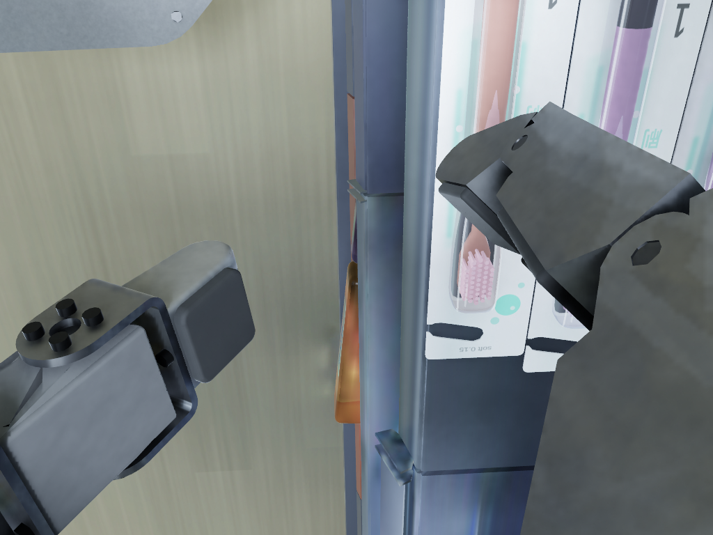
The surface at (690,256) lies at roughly seventy-three millimetres from the camera.
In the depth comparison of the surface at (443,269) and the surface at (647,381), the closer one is the surface at (647,381).
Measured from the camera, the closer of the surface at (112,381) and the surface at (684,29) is the surface at (112,381).
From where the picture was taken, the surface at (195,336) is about one hundred fifty-two millimetres away.
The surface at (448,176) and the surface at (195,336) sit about sixty-eight millimetres from each other.
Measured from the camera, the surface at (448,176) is one hundred fifty-two millimetres away.
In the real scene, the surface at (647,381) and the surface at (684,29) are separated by two hundred fifty-one millimetres, point to point.
